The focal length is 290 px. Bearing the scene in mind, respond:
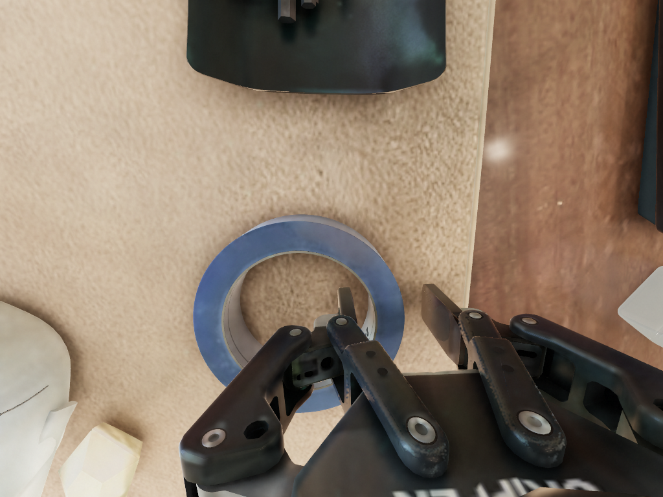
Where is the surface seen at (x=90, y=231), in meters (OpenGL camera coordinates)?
(-0.135, 0.010, -0.164)

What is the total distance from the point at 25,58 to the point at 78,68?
2.5 cm

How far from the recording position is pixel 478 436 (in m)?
0.069

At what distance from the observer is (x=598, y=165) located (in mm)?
169

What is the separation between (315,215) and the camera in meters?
0.162

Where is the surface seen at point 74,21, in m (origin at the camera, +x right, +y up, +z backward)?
(-0.123, 0.108, -0.139)

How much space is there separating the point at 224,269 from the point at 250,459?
3.57 inches

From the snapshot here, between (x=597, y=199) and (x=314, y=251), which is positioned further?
(x=597, y=199)

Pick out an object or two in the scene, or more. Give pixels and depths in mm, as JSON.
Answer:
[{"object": "blue tape roll", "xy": [227, 349], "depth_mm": 152}]

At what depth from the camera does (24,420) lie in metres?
0.140

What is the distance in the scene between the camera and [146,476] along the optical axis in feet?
0.680

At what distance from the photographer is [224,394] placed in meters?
0.082

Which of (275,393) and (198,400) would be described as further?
(198,400)

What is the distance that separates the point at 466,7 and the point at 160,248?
0.203 m

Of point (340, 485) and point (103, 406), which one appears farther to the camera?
point (103, 406)

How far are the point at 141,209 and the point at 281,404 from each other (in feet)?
0.434

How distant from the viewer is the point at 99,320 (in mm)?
177

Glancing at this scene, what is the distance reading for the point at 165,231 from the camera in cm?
16.5
